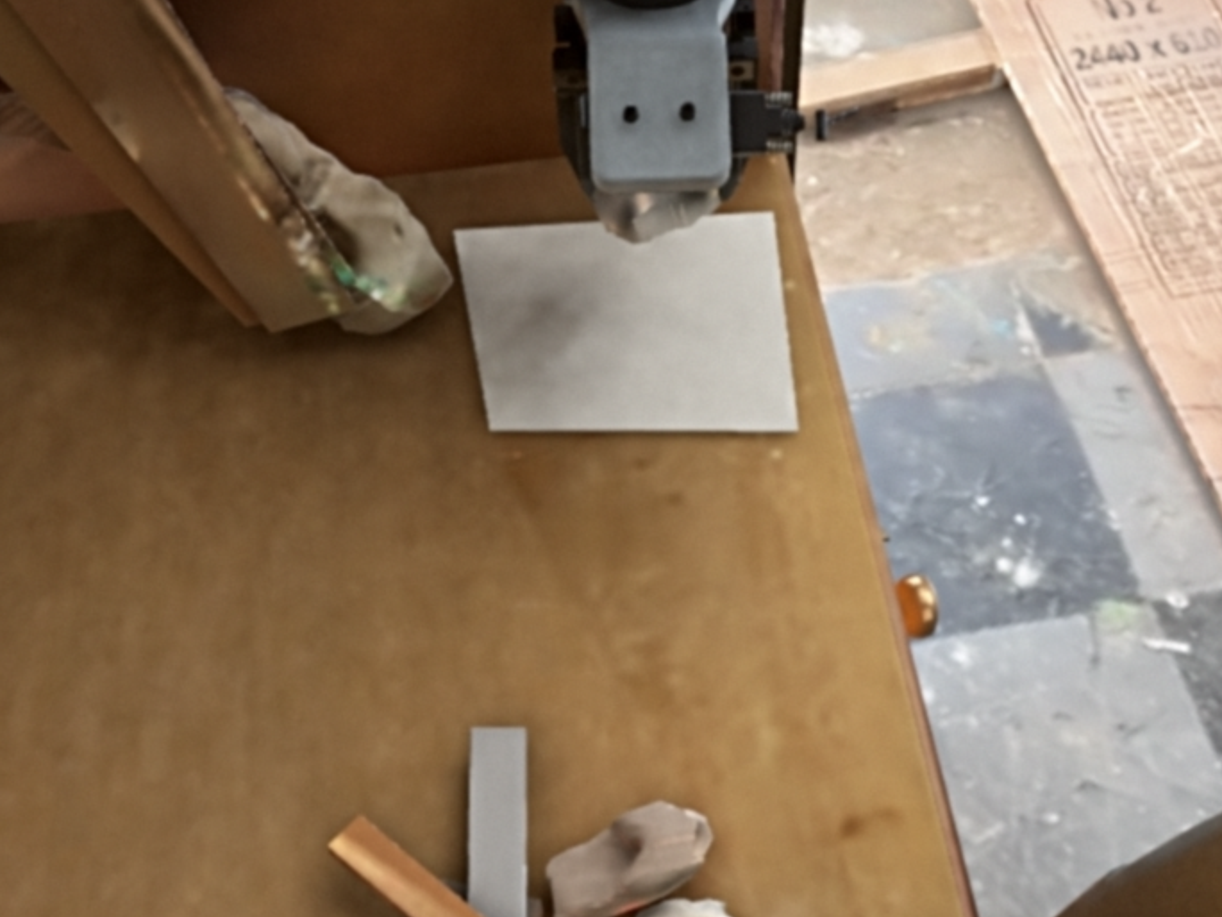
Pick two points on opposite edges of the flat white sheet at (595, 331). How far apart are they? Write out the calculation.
Real size ≈ 13.5 cm
Edge pixels: (473, 339), (785, 320)
Size in the image = √((785 - 473)² + (339 - 320)²) = 313 px
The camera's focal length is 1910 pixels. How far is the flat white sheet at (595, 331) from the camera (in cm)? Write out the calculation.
Distance = focal length · real size / size in the image = 1910 · 13.5 / 313 = 82.4 cm
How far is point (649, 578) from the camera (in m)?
0.750
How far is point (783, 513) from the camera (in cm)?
76.6
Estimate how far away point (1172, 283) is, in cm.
185.4
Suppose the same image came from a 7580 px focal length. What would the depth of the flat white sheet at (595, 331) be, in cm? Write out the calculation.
Distance = focal length · real size / size in the image = 7580 · 13.5 / 313 = 326.9 cm
